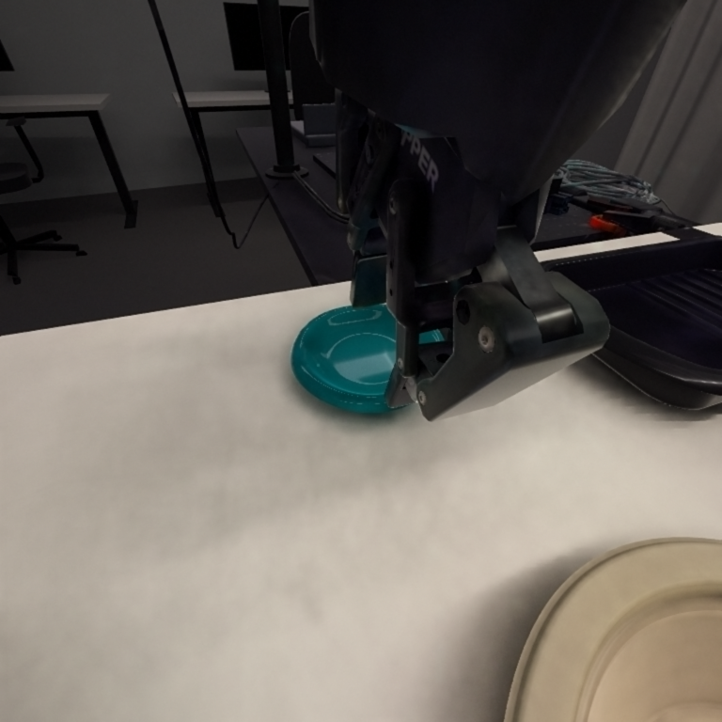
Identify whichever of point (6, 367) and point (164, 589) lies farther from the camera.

point (6, 367)

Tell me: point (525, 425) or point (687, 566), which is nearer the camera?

point (687, 566)

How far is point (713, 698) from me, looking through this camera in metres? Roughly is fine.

0.11

